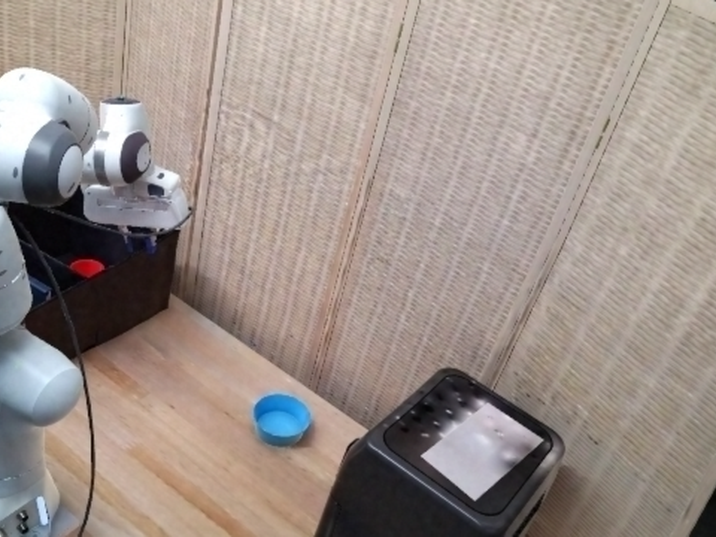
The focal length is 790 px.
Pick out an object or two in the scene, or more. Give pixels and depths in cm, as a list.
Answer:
- blue bowl [273, 415]: 165.9 cm
- pale grey rectangle [498, 442]: 128.5 cm

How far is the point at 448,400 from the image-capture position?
4.405 feet

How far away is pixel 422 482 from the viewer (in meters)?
1.19

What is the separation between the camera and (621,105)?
3.865ft

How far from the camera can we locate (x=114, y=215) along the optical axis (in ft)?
5.03

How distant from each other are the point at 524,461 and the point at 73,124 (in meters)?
0.85

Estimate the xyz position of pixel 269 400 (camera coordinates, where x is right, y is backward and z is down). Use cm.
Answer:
(-18.6, -164.9, 27.7)

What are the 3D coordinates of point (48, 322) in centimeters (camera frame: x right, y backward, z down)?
(-60.8, -154.9, 10.7)

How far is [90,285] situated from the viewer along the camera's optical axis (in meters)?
1.59

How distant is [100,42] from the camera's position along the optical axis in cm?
190.6

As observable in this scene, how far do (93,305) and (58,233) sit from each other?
35.4cm

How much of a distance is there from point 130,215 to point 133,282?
0.22 meters

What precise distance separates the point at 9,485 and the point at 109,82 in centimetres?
109.2

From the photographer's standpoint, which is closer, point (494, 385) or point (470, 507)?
point (470, 507)

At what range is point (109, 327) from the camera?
1716 millimetres

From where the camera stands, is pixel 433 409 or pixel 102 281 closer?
pixel 433 409

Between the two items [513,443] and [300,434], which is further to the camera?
[300,434]

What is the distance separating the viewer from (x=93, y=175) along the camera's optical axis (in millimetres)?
1359
